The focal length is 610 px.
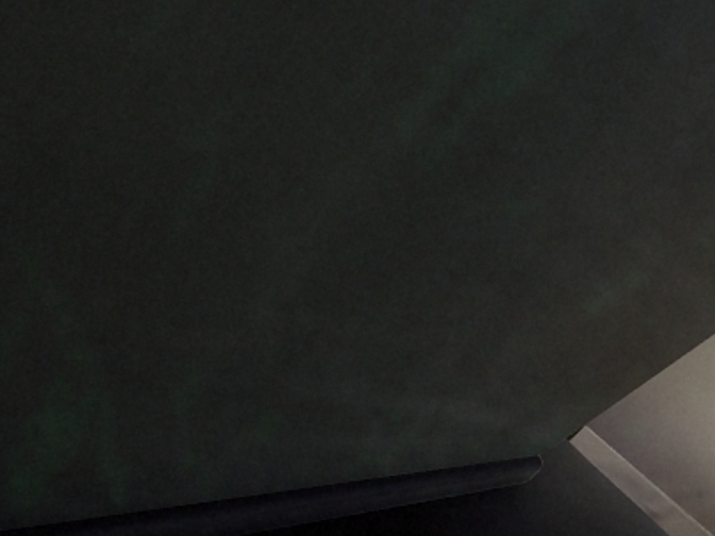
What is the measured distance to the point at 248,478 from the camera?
0.697ft

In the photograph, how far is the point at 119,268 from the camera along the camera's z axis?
11.2cm

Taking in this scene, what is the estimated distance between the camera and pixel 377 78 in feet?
0.37

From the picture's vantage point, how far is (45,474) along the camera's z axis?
0.490 feet

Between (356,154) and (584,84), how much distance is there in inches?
2.00

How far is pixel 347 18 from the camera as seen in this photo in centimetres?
10.1

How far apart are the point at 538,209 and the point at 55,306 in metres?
0.12

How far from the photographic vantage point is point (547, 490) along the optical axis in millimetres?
394

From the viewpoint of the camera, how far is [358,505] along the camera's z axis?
0.27 m

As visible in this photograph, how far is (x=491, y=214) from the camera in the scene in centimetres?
15.9

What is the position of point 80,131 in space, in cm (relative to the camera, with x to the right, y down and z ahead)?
(-4.2, -2.0, 8.9)

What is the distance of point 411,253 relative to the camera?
0.510 feet

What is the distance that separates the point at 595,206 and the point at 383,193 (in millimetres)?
73

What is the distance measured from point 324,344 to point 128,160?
8.5 cm

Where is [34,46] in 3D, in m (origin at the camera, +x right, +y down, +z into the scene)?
(-0.043, -0.029, 0.078)

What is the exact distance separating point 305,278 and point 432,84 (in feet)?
0.16

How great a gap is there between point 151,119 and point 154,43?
1.2 centimetres

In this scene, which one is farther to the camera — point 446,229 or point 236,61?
point 446,229

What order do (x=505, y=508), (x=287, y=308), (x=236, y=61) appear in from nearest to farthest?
(x=236, y=61), (x=287, y=308), (x=505, y=508)

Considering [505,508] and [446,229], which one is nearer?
[446,229]

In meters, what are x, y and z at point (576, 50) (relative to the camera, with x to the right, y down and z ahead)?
(0.039, -0.039, 0.132)

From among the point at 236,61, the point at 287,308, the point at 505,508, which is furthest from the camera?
the point at 505,508
